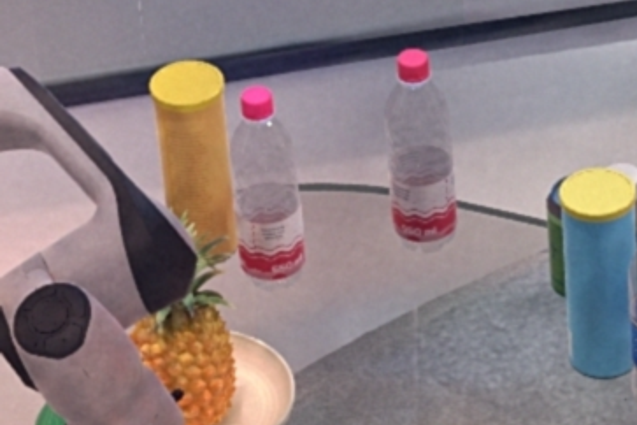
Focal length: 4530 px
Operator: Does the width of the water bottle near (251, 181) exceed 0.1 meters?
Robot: No
